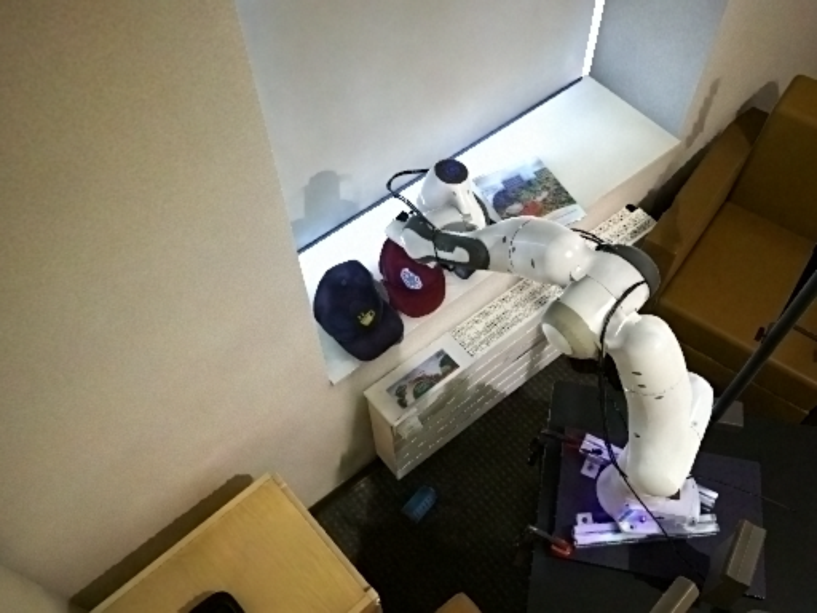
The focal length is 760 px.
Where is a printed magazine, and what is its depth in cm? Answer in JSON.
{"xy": [522, 187], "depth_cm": 223.8}
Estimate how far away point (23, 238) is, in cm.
104.3
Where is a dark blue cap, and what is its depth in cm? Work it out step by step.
Location: (371, 324)
Opposite edges: (326, 271), (382, 354)
Size in pixels = sqrt((382 - 326)^2 + (354 - 271)^2) = 100 px
Real size ≈ 26.4 cm
Depth = focal length * real size / size in pixels = 760 * 26.4 / 100 = 200.6 cm
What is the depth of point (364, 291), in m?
1.933
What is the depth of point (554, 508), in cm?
176.5
